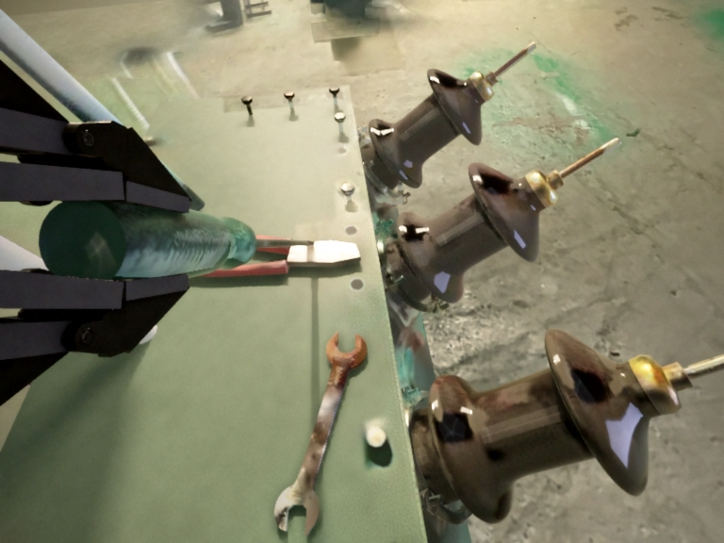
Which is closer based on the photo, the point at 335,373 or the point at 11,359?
the point at 11,359

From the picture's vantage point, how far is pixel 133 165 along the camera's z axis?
4.78 inches

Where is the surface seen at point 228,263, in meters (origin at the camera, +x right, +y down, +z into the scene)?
(-0.074, -0.004, 0.220)

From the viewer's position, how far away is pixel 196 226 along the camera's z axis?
162mm

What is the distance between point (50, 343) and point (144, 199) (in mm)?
50

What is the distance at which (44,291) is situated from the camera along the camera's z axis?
0.092 meters

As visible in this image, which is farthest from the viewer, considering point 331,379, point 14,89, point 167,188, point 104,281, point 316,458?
point 331,379

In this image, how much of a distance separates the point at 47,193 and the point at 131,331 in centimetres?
4.9

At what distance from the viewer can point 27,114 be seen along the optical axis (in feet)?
0.297

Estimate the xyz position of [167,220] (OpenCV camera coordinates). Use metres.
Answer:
(-0.069, -0.018, 0.140)

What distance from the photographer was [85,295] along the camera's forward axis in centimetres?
10.4

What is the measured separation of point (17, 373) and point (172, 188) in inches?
2.97

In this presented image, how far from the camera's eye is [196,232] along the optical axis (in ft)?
0.523

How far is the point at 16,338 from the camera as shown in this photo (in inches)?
3.55

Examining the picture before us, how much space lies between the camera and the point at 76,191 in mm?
100

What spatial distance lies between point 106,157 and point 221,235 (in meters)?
0.076

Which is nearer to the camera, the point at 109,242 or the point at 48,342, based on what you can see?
the point at 48,342
